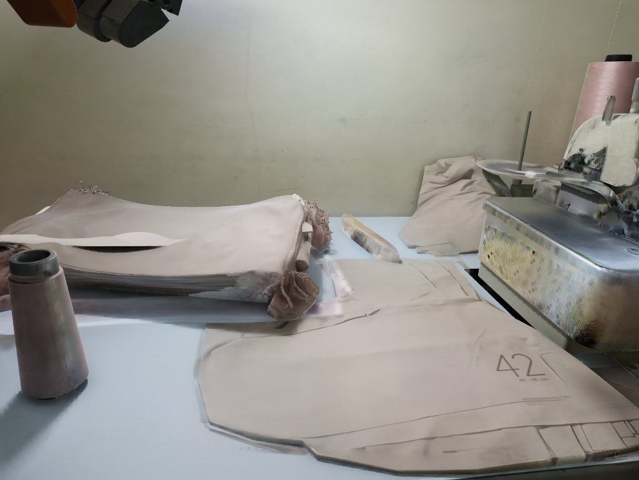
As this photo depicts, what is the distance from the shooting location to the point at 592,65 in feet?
2.35

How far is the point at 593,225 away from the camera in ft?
1.62

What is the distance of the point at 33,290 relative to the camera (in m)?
0.32

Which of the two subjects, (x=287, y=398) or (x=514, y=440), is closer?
(x=514, y=440)

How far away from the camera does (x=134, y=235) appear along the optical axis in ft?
1.72

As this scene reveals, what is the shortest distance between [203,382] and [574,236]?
36.9 cm

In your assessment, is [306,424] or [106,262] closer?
[306,424]

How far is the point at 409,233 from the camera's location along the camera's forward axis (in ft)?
2.38

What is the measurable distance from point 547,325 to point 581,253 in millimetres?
88

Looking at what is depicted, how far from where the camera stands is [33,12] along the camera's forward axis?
0.810 feet

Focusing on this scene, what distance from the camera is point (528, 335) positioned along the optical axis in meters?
0.45

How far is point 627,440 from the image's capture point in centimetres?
33.5

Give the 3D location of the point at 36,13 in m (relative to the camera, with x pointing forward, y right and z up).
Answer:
(0.248, -0.149, 0.119)

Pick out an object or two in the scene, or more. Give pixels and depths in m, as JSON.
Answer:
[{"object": "round thread stand", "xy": [526, 170], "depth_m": 0.743}, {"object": "thin pink thread cone", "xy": [42, 353], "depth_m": 0.336}]

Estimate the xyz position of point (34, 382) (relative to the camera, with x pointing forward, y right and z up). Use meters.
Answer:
(0.342, -0.207, -0.103)

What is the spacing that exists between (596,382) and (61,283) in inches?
16.70

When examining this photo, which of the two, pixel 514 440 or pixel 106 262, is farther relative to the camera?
pixel 106 262

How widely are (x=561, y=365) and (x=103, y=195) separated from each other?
557mm
